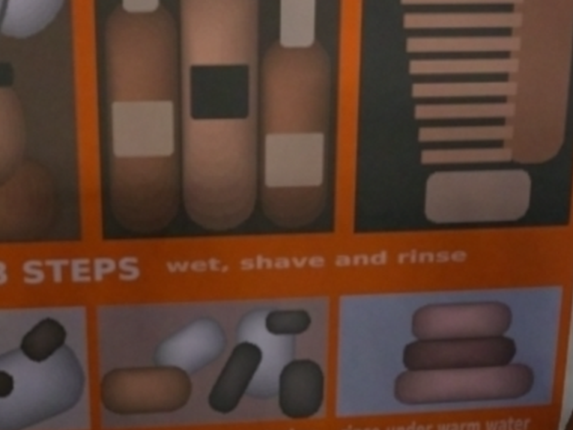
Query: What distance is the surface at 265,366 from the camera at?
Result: About 151 mm.
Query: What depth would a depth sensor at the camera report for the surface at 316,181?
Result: 146 mm, roughly.
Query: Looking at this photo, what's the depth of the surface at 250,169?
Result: Maybe 144 mm.
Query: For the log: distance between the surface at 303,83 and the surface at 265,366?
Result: About 38 mm apart.
